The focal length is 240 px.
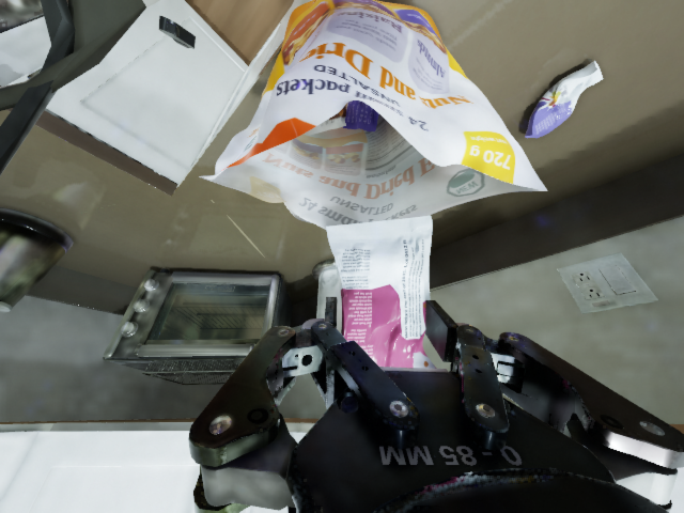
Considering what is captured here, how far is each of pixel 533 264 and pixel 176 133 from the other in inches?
37.71

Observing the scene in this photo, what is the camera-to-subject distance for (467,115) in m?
0.189

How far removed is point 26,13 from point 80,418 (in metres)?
1.033

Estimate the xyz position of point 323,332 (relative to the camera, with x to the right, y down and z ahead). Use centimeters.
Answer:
(-0.9, 3.6, 11.1)

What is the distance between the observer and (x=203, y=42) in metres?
0.835

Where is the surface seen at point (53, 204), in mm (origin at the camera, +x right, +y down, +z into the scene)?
(-682, -123, 560)

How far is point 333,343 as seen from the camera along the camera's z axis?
0.334 feet

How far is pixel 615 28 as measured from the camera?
30.5 centimetres

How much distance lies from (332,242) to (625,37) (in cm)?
49.5

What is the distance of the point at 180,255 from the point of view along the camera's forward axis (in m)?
0.744

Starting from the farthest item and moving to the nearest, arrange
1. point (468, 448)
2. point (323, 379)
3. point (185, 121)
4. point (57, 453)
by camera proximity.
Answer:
1. point (185, 121)
2. point (57, 453)
3. point (323, 379)
4. point (468, 448)

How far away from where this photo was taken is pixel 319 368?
4.56 inches

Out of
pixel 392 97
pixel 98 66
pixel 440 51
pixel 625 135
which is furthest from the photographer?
pixel 98 66

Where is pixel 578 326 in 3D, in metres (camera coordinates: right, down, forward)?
(0.473, 0.140, 0.472)

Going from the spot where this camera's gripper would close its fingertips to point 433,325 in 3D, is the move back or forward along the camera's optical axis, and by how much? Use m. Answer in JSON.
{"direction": "back", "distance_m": 0.023}

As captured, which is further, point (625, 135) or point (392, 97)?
point (625, 135)

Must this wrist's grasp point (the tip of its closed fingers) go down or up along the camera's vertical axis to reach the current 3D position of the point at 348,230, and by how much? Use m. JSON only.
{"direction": "up", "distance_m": 0.056}

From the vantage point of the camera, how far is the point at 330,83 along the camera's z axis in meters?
0.153

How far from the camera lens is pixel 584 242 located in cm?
52.0

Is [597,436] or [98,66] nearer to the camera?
[597,436]

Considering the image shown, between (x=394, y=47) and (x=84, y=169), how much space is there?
24.98 inches

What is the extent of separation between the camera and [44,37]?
489 millimetres

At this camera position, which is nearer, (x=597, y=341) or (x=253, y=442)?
(x=253, y=442)

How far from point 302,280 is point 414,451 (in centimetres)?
83.9

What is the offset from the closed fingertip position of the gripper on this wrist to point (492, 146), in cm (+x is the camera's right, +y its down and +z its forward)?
(8.5, -11.8, 0.5)

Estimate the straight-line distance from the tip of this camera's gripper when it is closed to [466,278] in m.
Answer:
0.581

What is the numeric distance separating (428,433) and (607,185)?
732 millimetres
